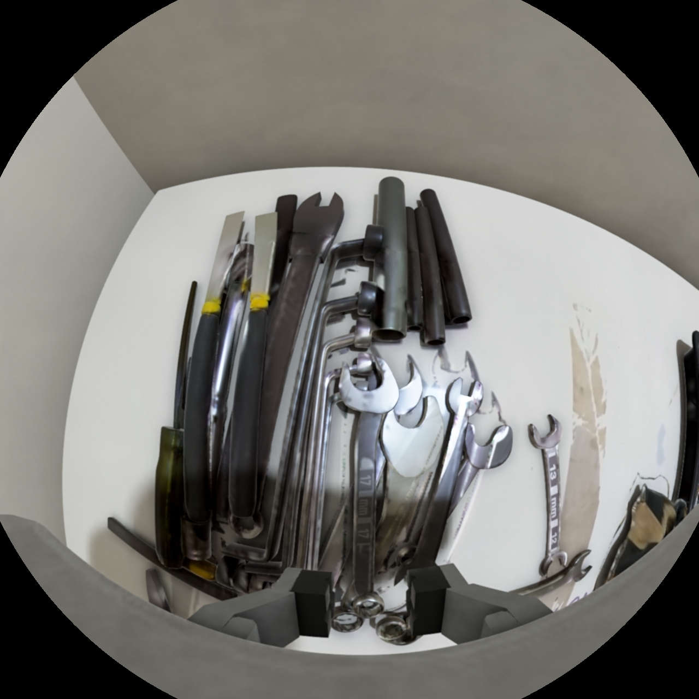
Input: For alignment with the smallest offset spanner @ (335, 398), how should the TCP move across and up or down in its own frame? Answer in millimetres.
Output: left 23 millimetres, then up 76 millimetres
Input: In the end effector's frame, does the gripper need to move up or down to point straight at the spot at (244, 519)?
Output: down
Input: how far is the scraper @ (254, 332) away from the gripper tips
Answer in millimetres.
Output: 159 millimetres
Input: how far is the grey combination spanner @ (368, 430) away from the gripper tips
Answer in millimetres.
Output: 103 millimetres
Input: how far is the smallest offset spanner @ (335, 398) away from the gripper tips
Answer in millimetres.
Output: 122 millimetres
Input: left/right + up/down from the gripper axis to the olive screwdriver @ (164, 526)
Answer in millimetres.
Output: left 149 millimetres, then down 30 millimetres
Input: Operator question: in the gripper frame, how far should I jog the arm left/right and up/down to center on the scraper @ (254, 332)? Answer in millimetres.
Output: left 76 millimetres, then up 118 millimetres
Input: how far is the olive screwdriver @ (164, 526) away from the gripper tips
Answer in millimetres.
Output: 170 millimetres
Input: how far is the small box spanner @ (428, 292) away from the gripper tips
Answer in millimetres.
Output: 181 millimetres
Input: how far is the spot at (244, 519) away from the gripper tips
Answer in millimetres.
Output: 140 millimetres
